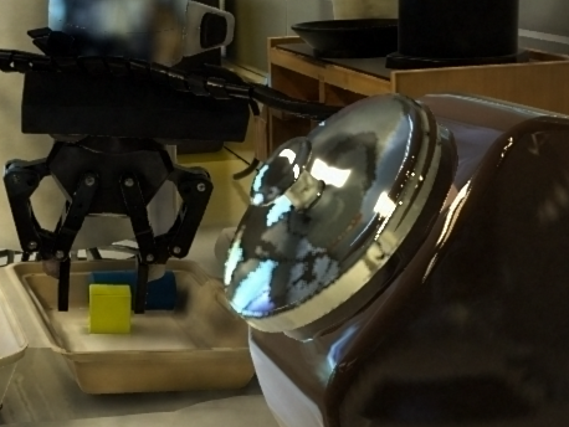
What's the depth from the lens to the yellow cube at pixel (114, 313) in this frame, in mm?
Roughly 926 millimeters.
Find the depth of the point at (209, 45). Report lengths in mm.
I'd estimate 896 millimeters.
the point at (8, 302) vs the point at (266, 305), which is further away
The point at (8, 302) is deeper.
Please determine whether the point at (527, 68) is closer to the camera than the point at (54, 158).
Yep
